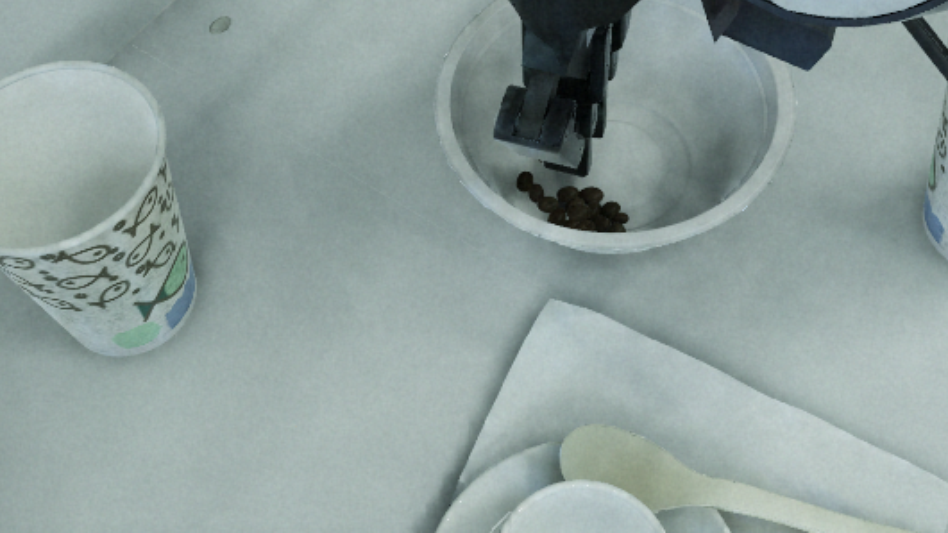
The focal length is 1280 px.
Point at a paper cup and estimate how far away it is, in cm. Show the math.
Location: (72, 138)
Opposite edges: (16, 283), (160, 110)
Size in the image = √((160 − 16)² + (283 − 110)²) = 225 px
Real size ≈ 8.5 cm
Distance = focal length × real size ÷ size in the image = 1280 × 8.5 ÷ 225 = 48.4 cm
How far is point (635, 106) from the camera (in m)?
0.614
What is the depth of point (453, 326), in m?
0.554
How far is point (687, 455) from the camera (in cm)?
51.2
